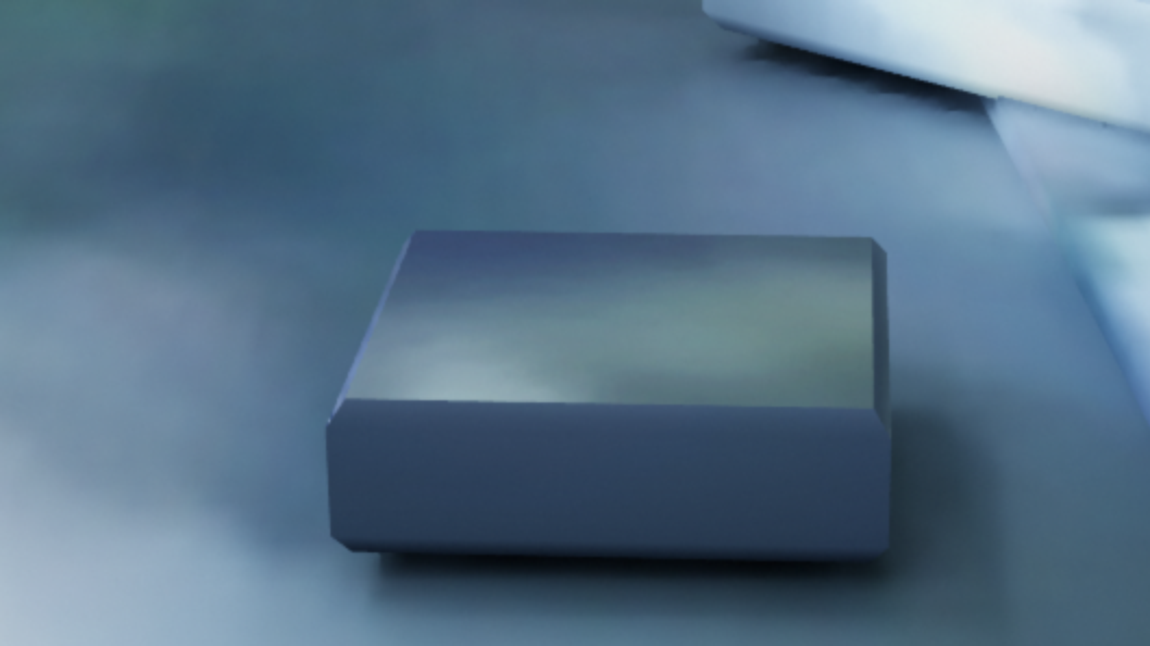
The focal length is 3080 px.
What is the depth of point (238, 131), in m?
0.727
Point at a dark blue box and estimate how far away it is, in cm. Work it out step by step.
Position in the image: (598, 331)
Opposite edges: (341, 388), (890, 400)
Span in the image = sqrt((890 - 341)^2 + (400 - 388)^2) = 549 px
True span: about 8.7 cm
Depth = focal length * true span / span in the image = 3080 * 8.7 / 549 = 48.8 cm
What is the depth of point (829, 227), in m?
0.661
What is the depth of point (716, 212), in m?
0.671
